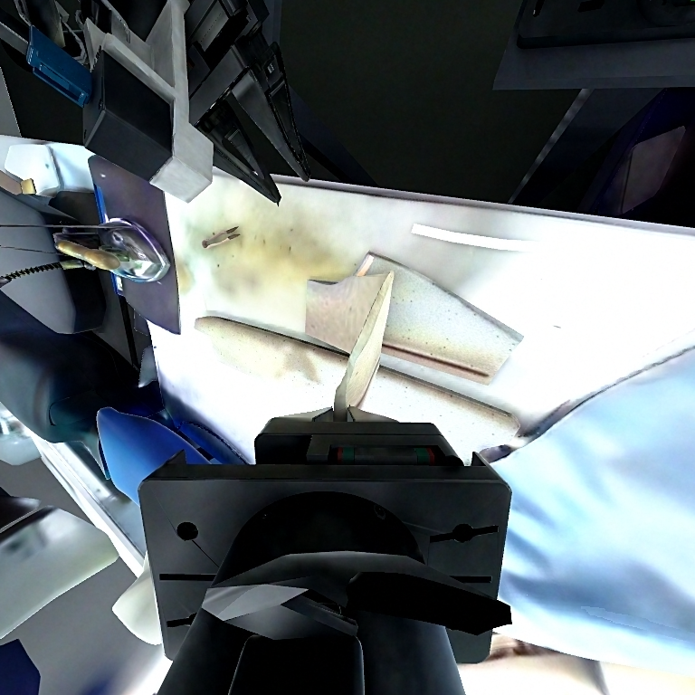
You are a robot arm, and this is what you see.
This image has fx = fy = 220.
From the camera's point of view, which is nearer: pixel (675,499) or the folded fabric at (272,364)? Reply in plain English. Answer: From the camera's viewpoint, the closer of pixel (675,499) and the folded fabric at (272,364) is pixel (675,499).
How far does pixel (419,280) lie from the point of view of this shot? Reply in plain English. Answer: The estimated depth of pixel (419,280) from the camera is 287 millimetres.
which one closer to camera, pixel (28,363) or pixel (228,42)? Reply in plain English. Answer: For pixel (28,363) versus pixel (228,42), closer to the camera is pixel (228,42).
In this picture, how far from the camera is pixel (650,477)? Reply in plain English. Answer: The image puts pixel (650,477) at a depth of 225 millimetres.
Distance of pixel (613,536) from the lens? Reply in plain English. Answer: Pixel (613,536) lies at roughly 241 millimetres from the camera.
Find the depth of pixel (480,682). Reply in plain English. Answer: From where the picture was taken, pixel (480,682) is about 378 millimetres away.
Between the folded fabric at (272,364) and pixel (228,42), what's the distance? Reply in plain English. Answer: The direct distance between the folded fabric at (272,364) and pixel (228,42) works out to 382 millimetres.
